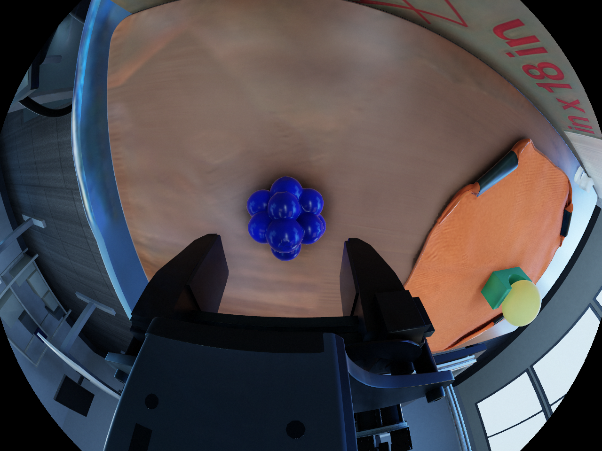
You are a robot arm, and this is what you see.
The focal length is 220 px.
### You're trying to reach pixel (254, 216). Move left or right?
left

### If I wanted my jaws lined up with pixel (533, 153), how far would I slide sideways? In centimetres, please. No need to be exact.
21 right

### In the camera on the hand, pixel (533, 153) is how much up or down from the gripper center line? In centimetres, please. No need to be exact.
6 up

